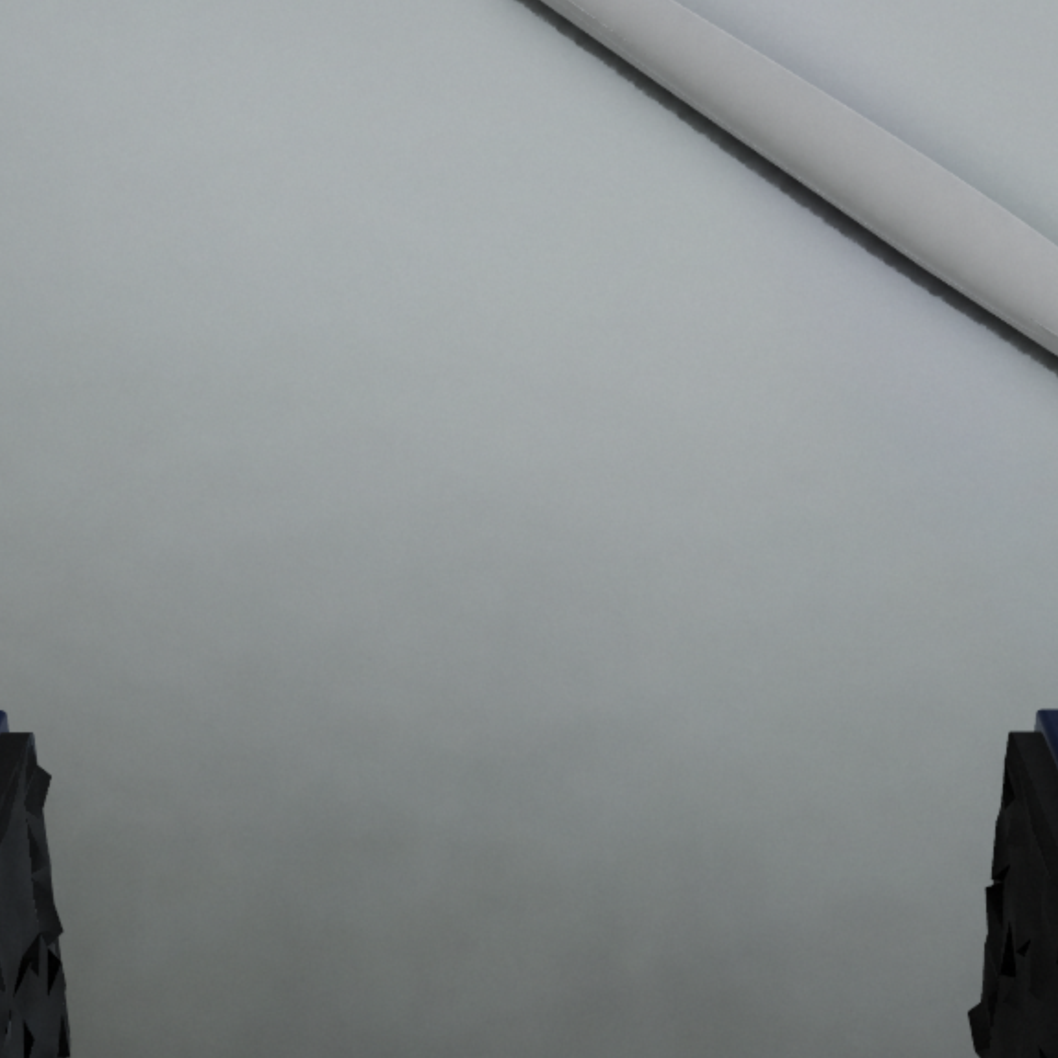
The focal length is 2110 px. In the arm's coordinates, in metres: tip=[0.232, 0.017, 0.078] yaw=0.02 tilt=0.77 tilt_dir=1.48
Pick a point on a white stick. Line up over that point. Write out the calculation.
White stick: pixel (1016, 287)
Going straight down, the gripper lands at: (437, 1047)
Error right in the image ≈ 0.073 m
Error up in the image ≈ 0.094 m
Image right, in the arm's axes = (cos(yaw), sin(yaw)) = (cos(0.02), sin(0.02)) = (1.000, 0.020)
Image up, in the arm's axes = (-sin(yaw), cos(yaw)) = (-0.020, 1.000)
Move = error right × image right + error up × image up = 0.073 × (1.000, 0.020) + 0.094 × (-0.020, 1.000) = (0.071, 0.095) m
New position = tip + move = (0.232, 0.017) + (0.071, 0.095) = (0.303, 0.112) m
Length of the move = √(0.071² + 0.095²) = 0.119 m
Lined up before the move (within 0.02 m)? 0.119 ≥ 0.02, so no
